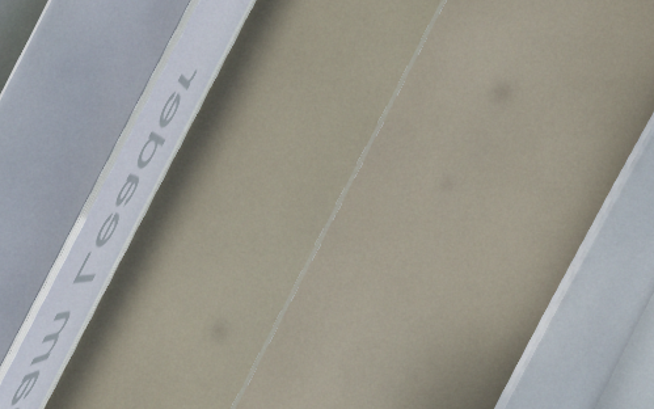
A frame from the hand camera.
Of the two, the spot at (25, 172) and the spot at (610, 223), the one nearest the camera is the spot at (610, 223).
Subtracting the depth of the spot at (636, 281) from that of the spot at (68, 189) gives 6.3 cm.
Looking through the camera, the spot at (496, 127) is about 22.0 cm away.
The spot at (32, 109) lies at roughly 22.4 cm from the camera.
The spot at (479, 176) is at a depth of 21.9 cm.
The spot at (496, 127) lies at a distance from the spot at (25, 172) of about 11.7 cm.
